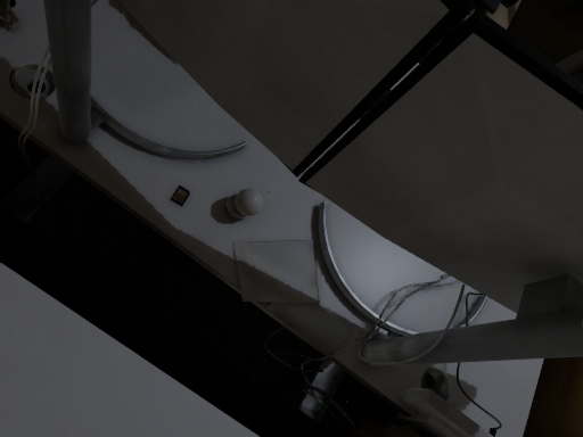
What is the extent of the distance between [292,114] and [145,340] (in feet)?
3.686

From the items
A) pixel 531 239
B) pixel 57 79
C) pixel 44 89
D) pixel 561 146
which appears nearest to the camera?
pixel 561 146

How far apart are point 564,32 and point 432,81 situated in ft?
7.501

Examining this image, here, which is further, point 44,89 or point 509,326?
point 44,89

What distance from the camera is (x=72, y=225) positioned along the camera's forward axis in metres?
1.470

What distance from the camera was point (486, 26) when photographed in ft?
1.166

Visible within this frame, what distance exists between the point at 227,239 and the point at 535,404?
80.9 centimetres

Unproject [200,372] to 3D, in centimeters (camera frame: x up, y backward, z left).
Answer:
(-49.7, -148.4, 29.2)

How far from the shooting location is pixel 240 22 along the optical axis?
0.480 m

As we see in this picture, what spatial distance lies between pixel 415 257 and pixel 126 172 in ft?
1.912

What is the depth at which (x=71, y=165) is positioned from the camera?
2.452 ft

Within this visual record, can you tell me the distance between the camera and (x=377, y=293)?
89.2 cm

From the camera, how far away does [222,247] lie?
0.801 m

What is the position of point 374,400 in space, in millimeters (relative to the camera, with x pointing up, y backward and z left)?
(-663, -1680, -301)

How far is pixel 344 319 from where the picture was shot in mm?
848

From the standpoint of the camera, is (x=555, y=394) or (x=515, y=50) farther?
(x=555, y=394)

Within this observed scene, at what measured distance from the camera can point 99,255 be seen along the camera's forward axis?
1.475 m
